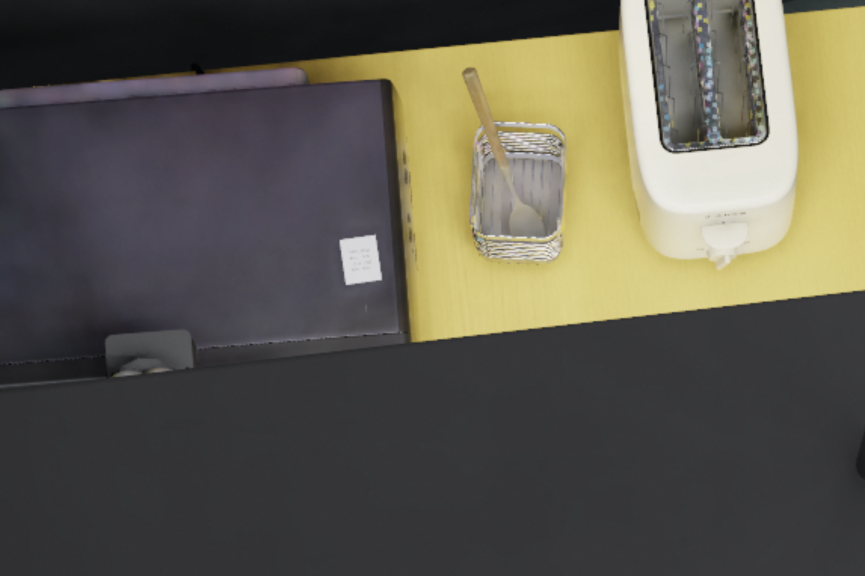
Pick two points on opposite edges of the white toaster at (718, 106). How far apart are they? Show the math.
True size ≈ 14.1 cm
Edges: (625, 117), (793, 99)
Size in the image = √((793 - 625)² + (117 - 99)²) = 169 px
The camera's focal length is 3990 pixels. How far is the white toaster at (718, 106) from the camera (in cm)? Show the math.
Distance = focal length × true size / size in the image = 3990 × 14.1 / 169 = 332.9 cm
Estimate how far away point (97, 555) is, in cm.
174.3
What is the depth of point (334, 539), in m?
1.748
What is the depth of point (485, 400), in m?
1.764
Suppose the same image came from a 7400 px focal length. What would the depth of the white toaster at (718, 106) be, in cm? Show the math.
Distance = focal length × true size / size in the image = 7400 × 14.1 / 169 = 617.4 cm
